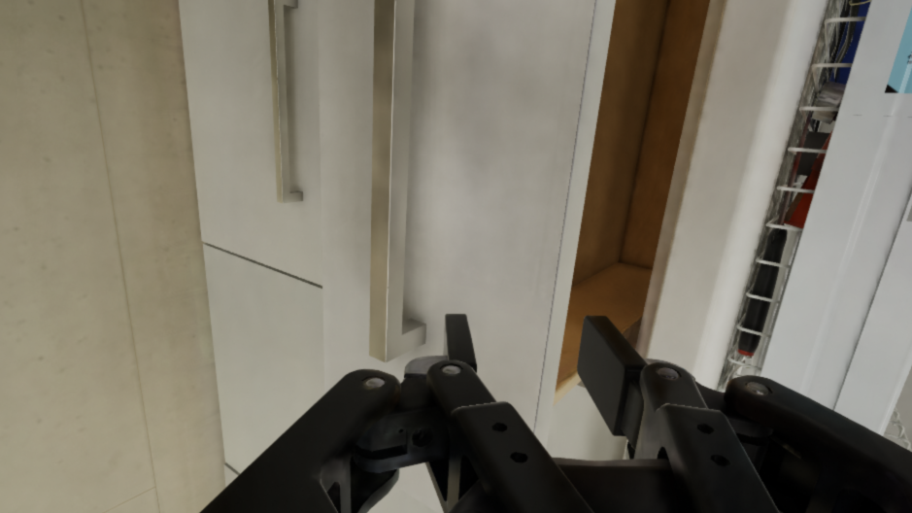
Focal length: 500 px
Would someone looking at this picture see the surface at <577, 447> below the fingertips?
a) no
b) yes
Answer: b
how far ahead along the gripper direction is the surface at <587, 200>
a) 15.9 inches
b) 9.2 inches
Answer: a
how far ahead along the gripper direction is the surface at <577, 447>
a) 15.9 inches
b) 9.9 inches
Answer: b
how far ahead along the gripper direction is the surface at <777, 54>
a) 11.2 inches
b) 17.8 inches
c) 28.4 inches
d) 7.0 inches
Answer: d
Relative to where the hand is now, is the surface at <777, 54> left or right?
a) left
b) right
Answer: b
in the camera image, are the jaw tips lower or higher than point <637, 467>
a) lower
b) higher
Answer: b
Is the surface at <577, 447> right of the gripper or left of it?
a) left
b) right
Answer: b
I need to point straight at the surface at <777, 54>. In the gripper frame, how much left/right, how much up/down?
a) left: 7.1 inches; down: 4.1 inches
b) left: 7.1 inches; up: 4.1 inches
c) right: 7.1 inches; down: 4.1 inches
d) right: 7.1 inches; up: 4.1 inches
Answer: d
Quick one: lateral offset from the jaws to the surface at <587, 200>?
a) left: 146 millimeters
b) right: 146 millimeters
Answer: b
